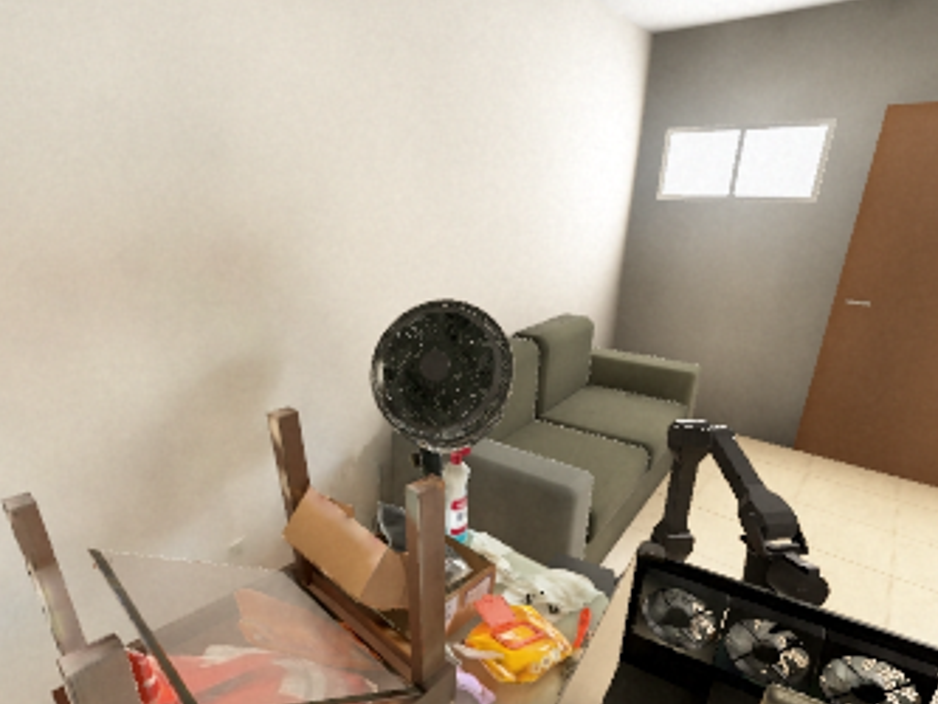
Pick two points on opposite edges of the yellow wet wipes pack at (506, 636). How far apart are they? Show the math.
Real span ≈ 17.3 cm
Edges: (473, 603), (543, 672)
Span in the image = sqrt((543 - 473)^2 + (672 - 603)^2) = 98 px
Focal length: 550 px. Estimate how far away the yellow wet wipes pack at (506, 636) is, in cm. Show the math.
Depth = focal length * real span / span in the image = 550 * 17.3 / 98 = 97.1 cm
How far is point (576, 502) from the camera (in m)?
1.998
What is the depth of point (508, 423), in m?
2.811
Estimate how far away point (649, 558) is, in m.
0.897
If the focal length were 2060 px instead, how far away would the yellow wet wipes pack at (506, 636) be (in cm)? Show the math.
Depth = focal length * real span / span in the image = 2060 * 17.3 / 98 = 363.7 cm
